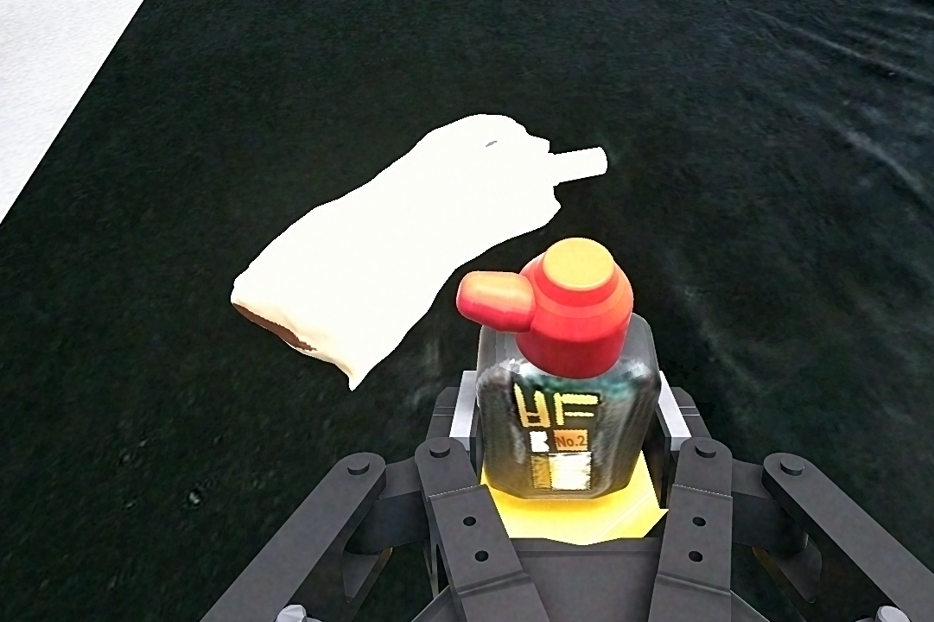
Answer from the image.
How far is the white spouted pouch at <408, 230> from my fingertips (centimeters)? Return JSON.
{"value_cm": 16.0}
